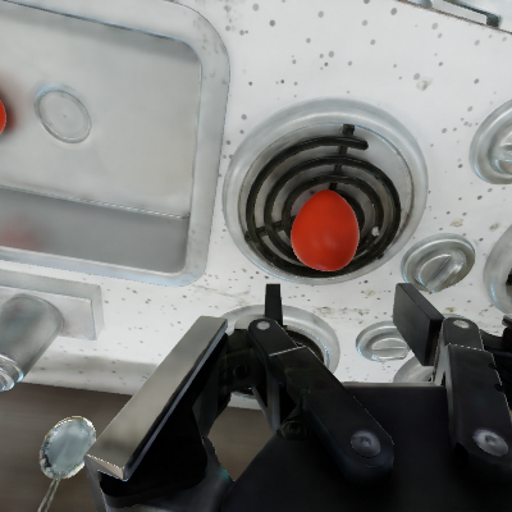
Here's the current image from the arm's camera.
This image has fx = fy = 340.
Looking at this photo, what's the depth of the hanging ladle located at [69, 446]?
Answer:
26.8 centimetres
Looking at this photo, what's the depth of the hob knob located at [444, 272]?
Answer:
24.3 centimetres
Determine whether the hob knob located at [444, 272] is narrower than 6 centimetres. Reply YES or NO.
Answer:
YES
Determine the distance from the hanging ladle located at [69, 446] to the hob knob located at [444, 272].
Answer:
31.8 centimetres
